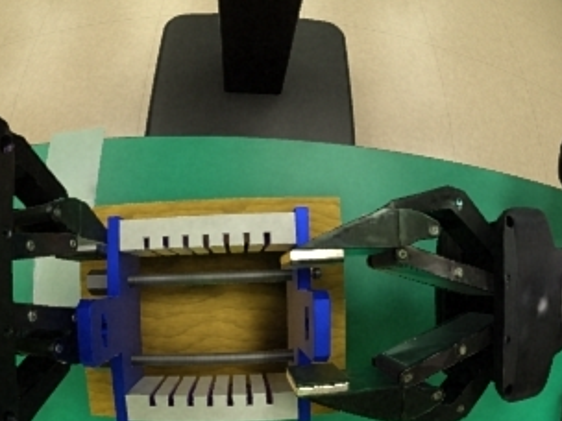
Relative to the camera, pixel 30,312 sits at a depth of 0.079m.
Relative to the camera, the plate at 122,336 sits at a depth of 0.134m.
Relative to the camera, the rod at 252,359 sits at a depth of 0.150m.
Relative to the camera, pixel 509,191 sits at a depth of 0.261m.
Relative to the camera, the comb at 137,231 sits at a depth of 0.143m.
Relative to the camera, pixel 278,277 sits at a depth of 0.160m.
